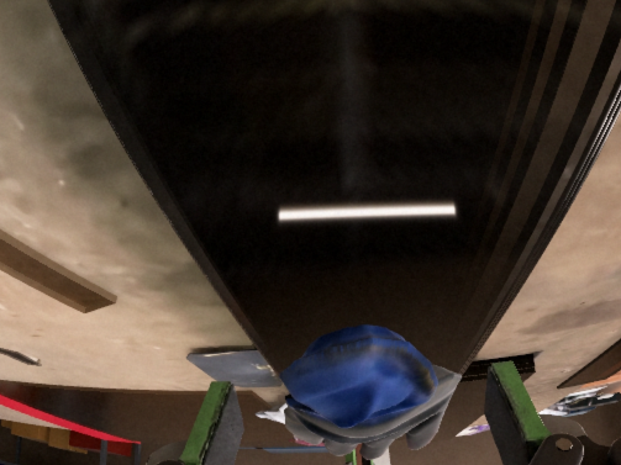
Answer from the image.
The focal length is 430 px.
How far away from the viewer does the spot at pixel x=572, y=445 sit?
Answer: 8.5 centimeters
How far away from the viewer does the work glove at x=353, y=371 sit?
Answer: 12.7 centimeters
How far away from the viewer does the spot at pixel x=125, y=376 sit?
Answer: 43.6 centimeters
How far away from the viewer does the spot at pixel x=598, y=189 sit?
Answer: 17.2 centimeters
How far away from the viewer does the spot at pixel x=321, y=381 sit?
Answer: 13.0 centimeters
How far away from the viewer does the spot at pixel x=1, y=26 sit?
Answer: 10.6 centimeters
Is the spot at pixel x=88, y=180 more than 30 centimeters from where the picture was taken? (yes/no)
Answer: no
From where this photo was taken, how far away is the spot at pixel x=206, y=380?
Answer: 43.4 centimeters
